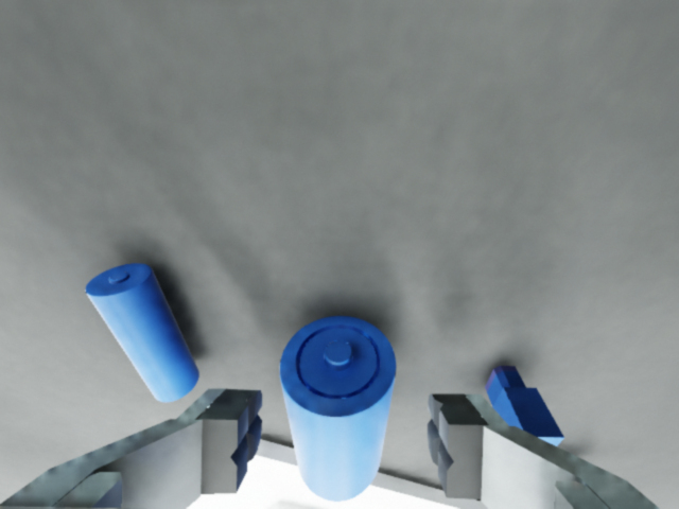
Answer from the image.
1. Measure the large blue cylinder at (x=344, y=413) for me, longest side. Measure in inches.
2.4 in
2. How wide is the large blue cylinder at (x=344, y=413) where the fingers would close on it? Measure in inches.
1.2 in
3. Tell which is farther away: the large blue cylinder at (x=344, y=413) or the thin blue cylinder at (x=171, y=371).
the thin blue cylinder
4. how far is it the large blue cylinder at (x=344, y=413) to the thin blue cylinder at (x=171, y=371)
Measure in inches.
2.5 in
